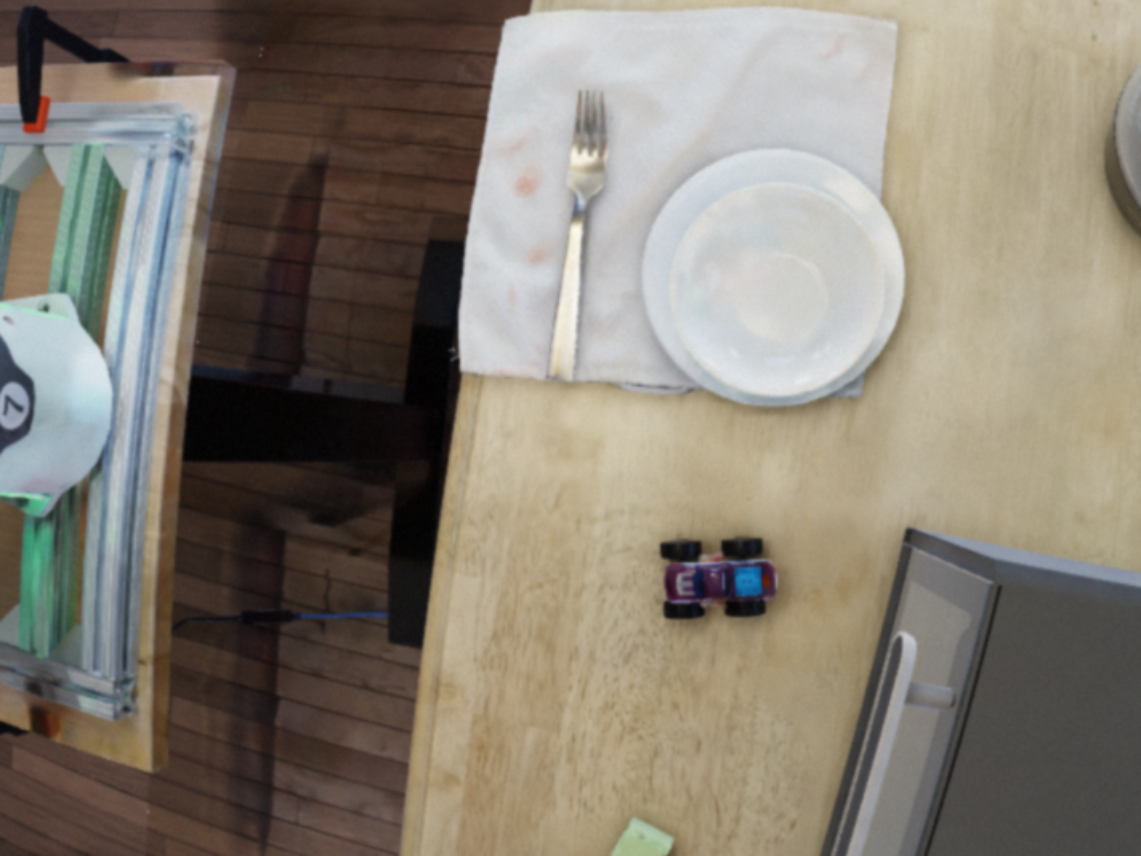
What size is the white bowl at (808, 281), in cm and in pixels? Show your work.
Physical size: about 13.7 cm
Opposite edges: (668, 289), (884, 289)
Size in the image = 884 - 668 = 216 px
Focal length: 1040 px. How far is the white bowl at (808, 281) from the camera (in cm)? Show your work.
Distance = focal length * physical size / size in the image = 1040 * 13.7 / 216 = 66.0 cm
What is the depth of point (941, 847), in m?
0.45
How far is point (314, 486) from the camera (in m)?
1.65
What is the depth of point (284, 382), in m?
1.55
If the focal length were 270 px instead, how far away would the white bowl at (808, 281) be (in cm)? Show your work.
Distance = focal length * physical size / size in the image = 270 * 13.7 / 216 = 17.1 cm
